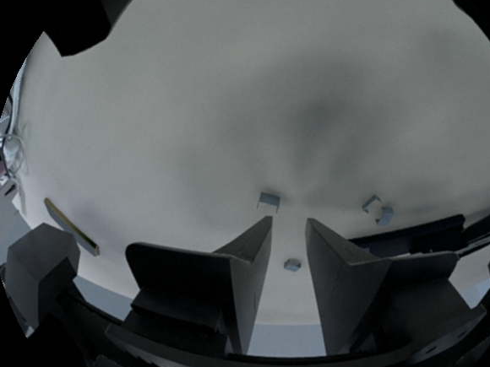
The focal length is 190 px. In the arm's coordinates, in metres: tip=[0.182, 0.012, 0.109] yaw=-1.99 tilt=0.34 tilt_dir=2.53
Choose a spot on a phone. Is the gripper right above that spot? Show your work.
Phone: at (77, 233)
Where the gripper would land: (290, 202)
Error right in the image ≈ -0.368 m
Error up in the image ≈ -0.121 m
Image right, in the arm's axes = (cos(yaw), sin(yaw)) = (cos(-1.99), sin(-1.99)) = (-0.407, -0.913)
Image up, in the arm's axes = (-sin(yaw), cos(yaw)) = (0.913, -0.407)
Move = error right * image right + error up * image up = -0.368 * (-0.407, -0.913) + (-0.121) * (0.913, -0.407) = (0.039, 0.385) m
Goal = tip + move = (0.182, 0.012) + (0.039, 0.385) = (0.221, 0.397) m
Distance to move = sqrt(0.039^2 + 0.385^2) = 0.387 m
Lined up (within 0.02 m)? 0.387 >= 0.02, so no
